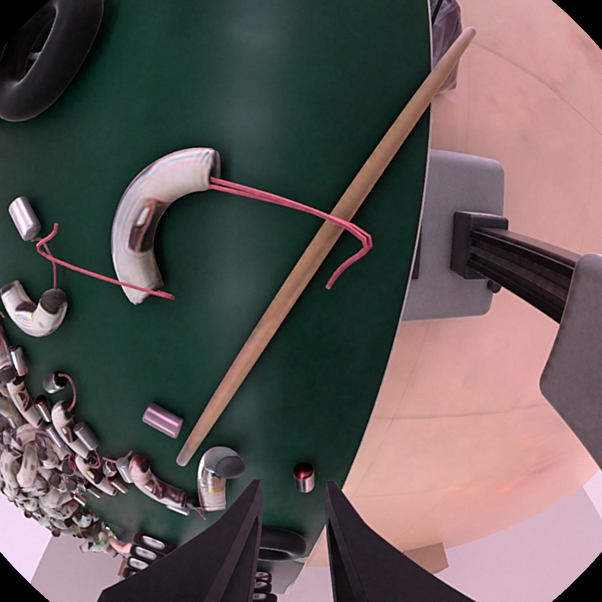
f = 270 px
Compute the depth of the cylinder @ column 166, row 422 in camera coordinates. Use centimeters. Return JSON.
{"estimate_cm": 10.7}
What's the difference between how far the spot at column 515, row 269 is and how far the white curved tube @ column 183, row 165 is from the camera, in centimeters? Return JSON.
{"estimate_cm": 30.9}
What depth would a depth sensor at the camera report for the long wooden stick @ column 260, row 333, in centimeters? Return JSON.
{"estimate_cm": 9.0}
What depth would a depth sensor at the camera report for the spot at column 86, row 176, in centimeters? Return JSON.
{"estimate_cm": 7.3}
Could you estimate how far the spot at column 522, row 272 is from the camera, in centimeters? Return JSON.
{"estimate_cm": 35.4}
